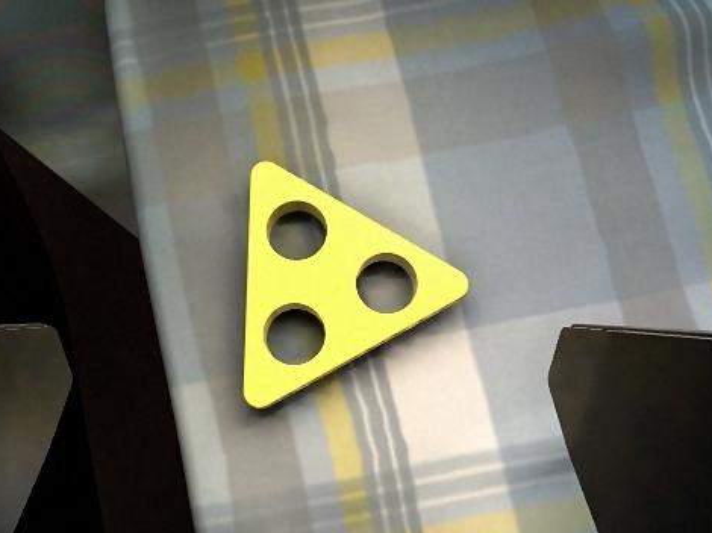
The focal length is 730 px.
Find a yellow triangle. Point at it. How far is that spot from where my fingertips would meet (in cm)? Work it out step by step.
Where the fingertips would meet: at (309, 350), depth ≈ 10.9 cm
Yellow triangle: at (324, 274), depth ≈ 15.1 cm
Ahead = object depth - fingertip depth = 15.1 - 10.9 = 4.2 cm
Right of the fingertips ≈ 0.2 cm
Down from the fingertips ≈ -1.3 cm
Distance = √(ahead² + right² + down²) = √(4.2² + 0.2² + (-1.3)²) = 4.4 cm
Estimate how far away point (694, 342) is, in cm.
6.8
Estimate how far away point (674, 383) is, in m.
0.072
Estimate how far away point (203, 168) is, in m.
0.164
